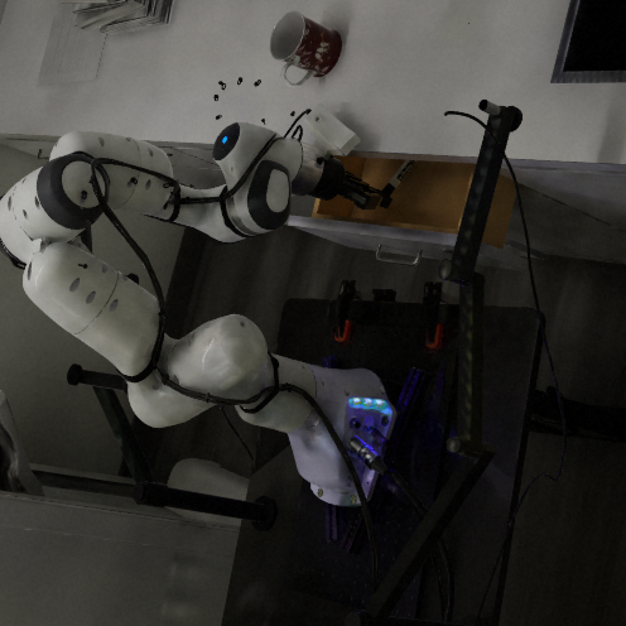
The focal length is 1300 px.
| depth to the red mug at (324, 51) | 8 ft |
